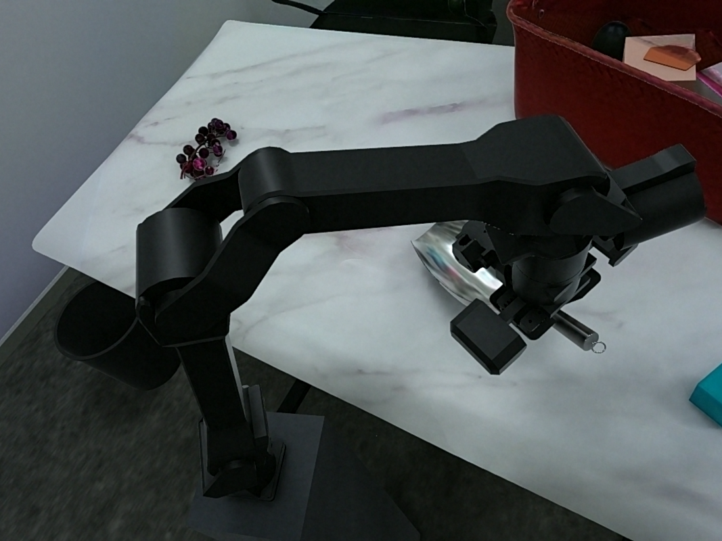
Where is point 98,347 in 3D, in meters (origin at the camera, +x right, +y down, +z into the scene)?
(-0.745, 0.220, 1.618)

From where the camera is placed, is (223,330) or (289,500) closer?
(223,330)

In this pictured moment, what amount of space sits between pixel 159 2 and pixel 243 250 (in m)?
1.971

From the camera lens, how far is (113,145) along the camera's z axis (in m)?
1.968

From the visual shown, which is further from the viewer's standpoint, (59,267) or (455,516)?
(59,267)

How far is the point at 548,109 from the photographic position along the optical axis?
31.01 inches

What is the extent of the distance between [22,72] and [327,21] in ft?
2.939

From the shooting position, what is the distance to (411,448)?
53.81 inches

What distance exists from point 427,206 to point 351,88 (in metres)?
0.725

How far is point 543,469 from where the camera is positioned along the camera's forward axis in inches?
23.51

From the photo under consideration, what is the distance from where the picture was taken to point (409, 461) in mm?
1350

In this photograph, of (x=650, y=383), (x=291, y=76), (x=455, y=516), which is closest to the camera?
(x=650, y=383)

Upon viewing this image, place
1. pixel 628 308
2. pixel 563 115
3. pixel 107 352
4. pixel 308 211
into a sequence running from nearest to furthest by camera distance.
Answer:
pixel 308 211
pixel 628 308
pixel 563 115
pixel 107 352

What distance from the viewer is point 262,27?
47.73 inches

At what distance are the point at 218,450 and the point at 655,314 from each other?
49.3 cm

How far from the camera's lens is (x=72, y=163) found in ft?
6.098

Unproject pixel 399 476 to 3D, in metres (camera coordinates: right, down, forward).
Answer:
(0.089, 0.477, 1.336)

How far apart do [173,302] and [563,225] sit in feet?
0.808

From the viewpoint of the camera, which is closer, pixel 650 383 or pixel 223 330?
pixel 223 330

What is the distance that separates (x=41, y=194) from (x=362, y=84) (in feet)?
4.195

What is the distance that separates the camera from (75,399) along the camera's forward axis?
66.32 inches

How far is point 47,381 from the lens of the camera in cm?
175.0

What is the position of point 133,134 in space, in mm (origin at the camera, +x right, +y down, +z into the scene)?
(-441, -264, 1108)
